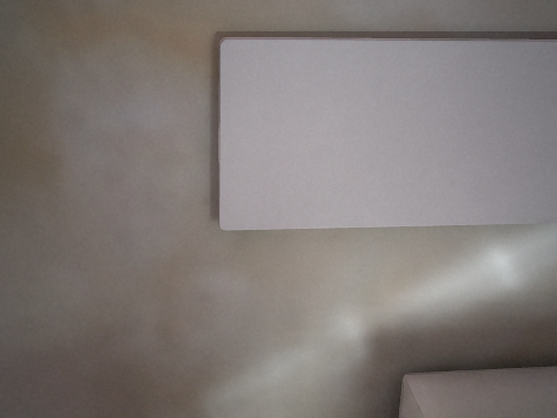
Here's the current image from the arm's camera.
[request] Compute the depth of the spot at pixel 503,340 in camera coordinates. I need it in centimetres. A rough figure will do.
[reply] roughly 12 centimetres
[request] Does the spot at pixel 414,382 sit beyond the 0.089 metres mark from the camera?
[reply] yep
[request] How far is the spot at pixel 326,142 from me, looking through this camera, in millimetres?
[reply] roughly 104 millimetres
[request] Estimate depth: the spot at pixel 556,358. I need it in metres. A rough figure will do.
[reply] roughly 0.12 metres
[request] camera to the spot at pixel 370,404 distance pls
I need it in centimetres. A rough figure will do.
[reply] roughly 12 centimetres
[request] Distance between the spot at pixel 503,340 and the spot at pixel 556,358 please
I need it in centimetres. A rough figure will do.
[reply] roughly 1 centimetre
